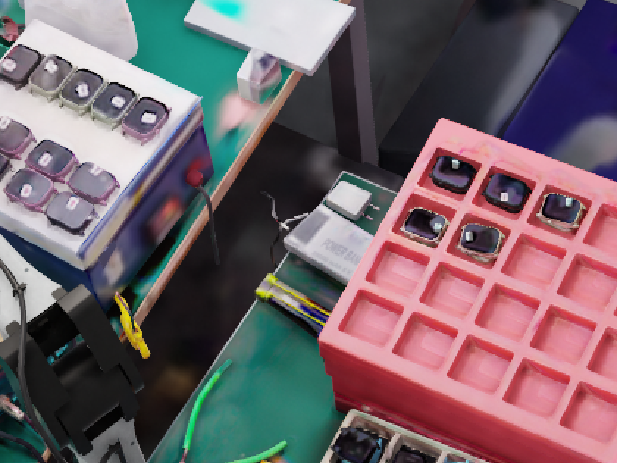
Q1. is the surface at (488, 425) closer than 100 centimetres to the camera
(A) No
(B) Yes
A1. (A) No

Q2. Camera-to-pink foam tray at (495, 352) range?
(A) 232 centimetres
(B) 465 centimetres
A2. (A) 232 centimetres

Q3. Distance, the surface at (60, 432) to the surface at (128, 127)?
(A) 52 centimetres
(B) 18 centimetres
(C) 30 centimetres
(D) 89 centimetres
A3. (A) 52 centimetres

